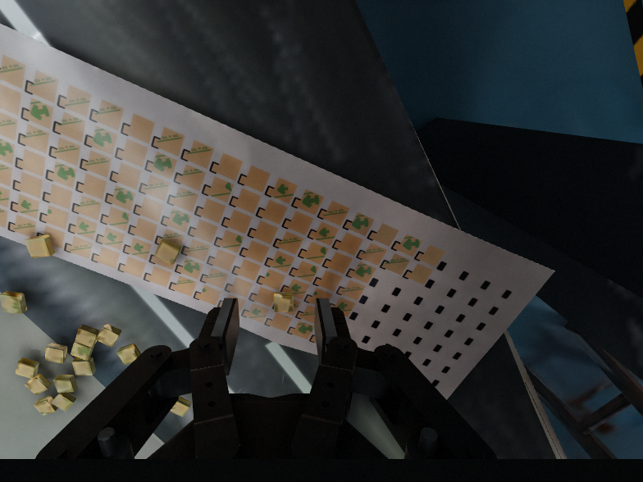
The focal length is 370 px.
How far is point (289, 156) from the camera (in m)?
0.176
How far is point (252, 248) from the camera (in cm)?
19.6
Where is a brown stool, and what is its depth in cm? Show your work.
Location: (627, 384)
Opposite edges: (580, 445), (642, 386)
Span in the image = sqrt((642 - 580)^2 + (445 - 386)^2) = 86 px
Real span: about 21.1 cm
Distance = focal length * real span / span in the image = 370 * 21.1 / 86 = 90.8 cm
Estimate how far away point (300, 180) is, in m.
0.181
